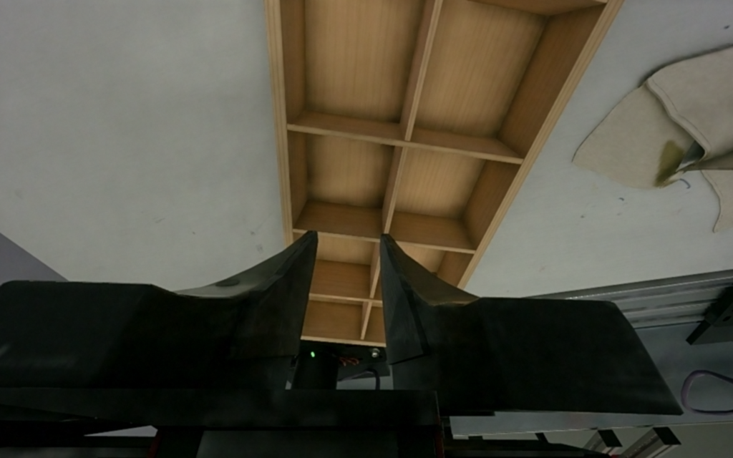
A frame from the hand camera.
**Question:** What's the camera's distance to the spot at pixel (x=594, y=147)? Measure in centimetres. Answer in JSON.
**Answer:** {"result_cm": 19.3}

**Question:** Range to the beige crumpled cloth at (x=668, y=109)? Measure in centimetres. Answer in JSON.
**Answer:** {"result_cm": 17.1}

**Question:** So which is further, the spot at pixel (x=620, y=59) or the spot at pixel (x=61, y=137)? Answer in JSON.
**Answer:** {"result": "spot at pixel (x=61, y=137)"}

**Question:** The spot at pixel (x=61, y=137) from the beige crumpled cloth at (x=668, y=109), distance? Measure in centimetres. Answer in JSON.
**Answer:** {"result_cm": 45.5}

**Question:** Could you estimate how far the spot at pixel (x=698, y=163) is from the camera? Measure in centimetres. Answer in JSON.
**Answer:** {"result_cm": 18.6}

